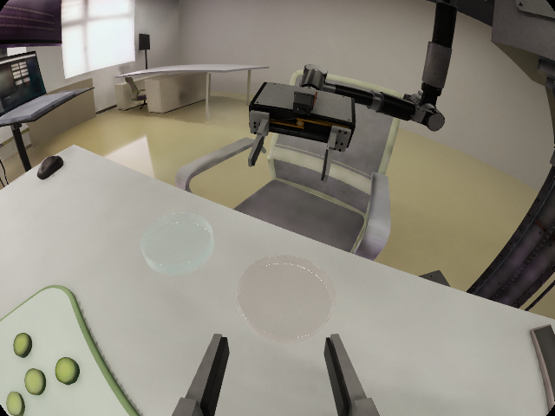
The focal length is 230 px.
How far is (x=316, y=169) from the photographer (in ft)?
2.74

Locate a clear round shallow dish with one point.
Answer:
[280,308]

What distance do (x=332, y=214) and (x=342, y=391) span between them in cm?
74.5

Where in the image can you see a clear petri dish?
(177,243)

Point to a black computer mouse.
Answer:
(54, 163)

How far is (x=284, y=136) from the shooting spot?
0.83 meters

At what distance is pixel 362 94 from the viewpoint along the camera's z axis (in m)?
0.46

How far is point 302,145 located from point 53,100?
0.95 meters

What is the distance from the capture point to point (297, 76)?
759 millimetres

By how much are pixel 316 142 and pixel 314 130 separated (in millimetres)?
498

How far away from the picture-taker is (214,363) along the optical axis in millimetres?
85

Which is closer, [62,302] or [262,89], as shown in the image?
[62,302]

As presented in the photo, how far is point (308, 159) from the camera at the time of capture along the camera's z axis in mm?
831

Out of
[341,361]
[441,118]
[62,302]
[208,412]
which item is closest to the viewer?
[208,412]

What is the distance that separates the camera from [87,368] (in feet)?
0.44

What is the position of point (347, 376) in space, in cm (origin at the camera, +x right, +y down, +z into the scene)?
(2.9, 7.0, 7.7)

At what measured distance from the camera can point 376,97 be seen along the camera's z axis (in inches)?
18.14

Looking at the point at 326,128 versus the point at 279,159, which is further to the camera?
the point at 279,159

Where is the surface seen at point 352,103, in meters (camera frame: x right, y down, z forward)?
(0.118, -0.164, 0.331)

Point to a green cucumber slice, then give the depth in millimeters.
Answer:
[66,365], 125 millimeters

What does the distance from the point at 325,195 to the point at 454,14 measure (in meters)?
0.78
